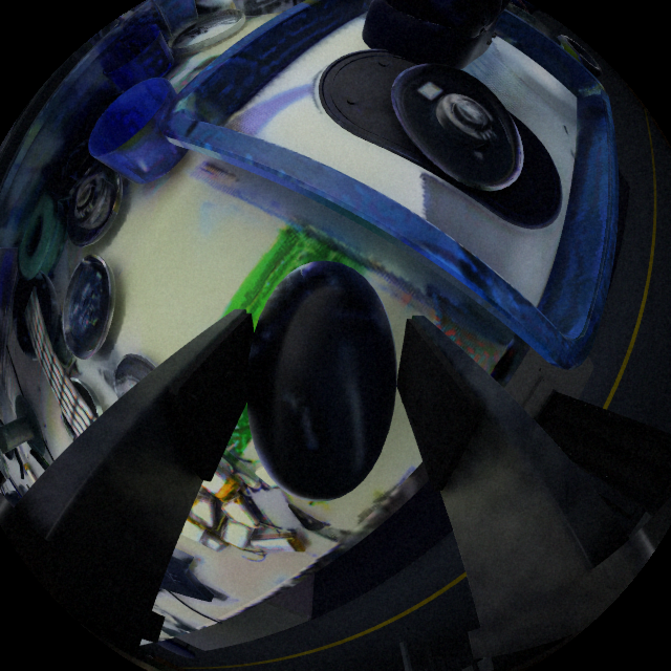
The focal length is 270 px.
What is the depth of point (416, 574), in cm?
98.5
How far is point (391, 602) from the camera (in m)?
1.005
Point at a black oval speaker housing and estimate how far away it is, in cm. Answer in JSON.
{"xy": [455, 139], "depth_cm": 11.0}
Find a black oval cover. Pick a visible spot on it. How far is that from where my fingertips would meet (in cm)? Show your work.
Where the fingertips would meet: at (327, 351), depth ≈ 8.2 cm
Black oval cover: at (324, 352), depth ≈ 6.5 cm
Forward = object depth − fingertip depth = 6.5 − 8.2 = -1.7 cm
Right of the fingertips ≈ 0.0 cm
Down from the fingertips ≈ -0.1 cm
Distance = √(forward² + right² + down²) = √((-1.7)² + 0.0² + (-0.1)²) = 1.7 cm
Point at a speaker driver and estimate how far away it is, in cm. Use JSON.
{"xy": [95, 195], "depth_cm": 11.8}
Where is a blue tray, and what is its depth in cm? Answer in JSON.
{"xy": [454, 233], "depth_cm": 12.3}
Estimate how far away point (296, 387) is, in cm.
6.4
